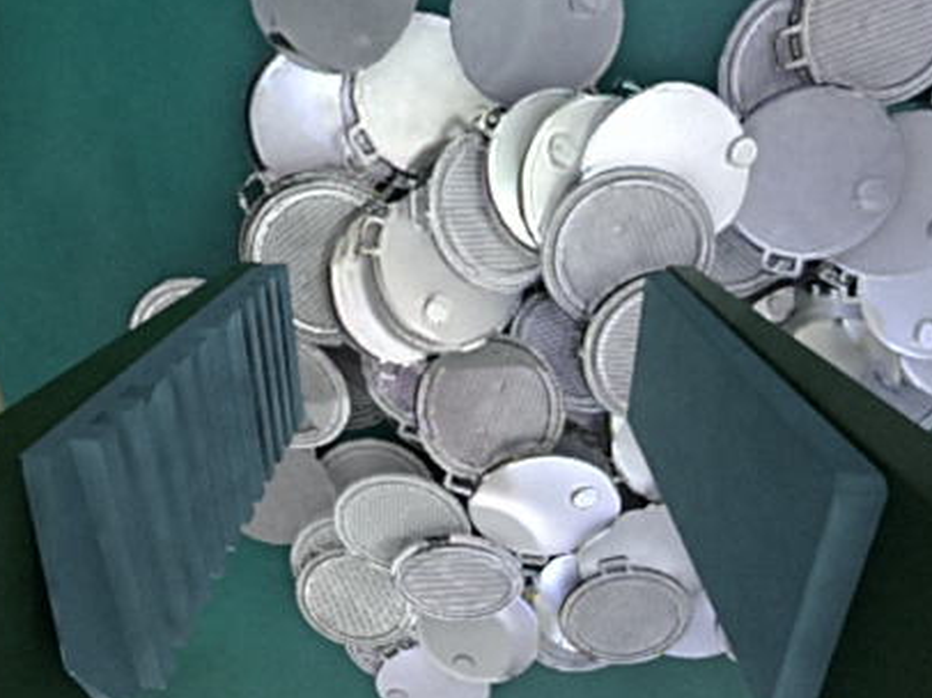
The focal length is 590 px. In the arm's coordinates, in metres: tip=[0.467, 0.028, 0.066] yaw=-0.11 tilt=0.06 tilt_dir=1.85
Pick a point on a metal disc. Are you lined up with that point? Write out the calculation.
Metal disc: pixel (646, 621)
Where the gripper would land: (472, 253)
Gap right in the image ≈ 0.057 m
Gap up in the image ≈ -0.119 m
Image right, in the arm's axes = (cos(yaw), sin(yaw)) = (cos(-0.11), sin(-0.11)) = (0.994, -0.110)
Image up, in the arm's axes = (-sin(yaw), cos(yaw)) = (0.110, 0.994)
Move = gap right * image right + gap up * image up = 0.057 * (0.994, -0.110) + (-0.119) * (0.110, 0.994) = (0.044, -0.125) m
New position = tip + move = (0.467, 0.028) + (0.044, -0.125) = (0.511, -0.097) m
Distance to move = sqrt(0.044^2 + (-0.125)^2) = 0.133 m
Lined up (within 0.02 m)? 0.133 >= 0.02, so no
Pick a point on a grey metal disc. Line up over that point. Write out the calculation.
Grey metal disc: pixel (501, 28)
Where the gripper would land: (472, 253)
Gap right in the image ≈ 0.006 m
Gap up in the image ≈ 0.052 m
Image right, in the arm's axes = (cos(yaw), sin(yaw)) = (cos(-0.11), sin(-0.11)) = (0.994, -0.110)
Image up, in the arm's axes = (-sin(yaw), cos(yaw)) = (0.110, 0.994)
Move = gap right * image right + gap up * image up = 0.006 * (0.994, -0.110) + 0.052 * (0.110, 0.994) = (0.012, 0.051) m
New position = tip + move = (0.467, 0.028) + (0.012, 0.051) = (0.479, 0.079) m
Distance to move = sqrt(0.012^2 + 0.051^2) = 0.052 m
Lined up to begin with (within 0.02 m)? 0.052 >= 0.02, so no
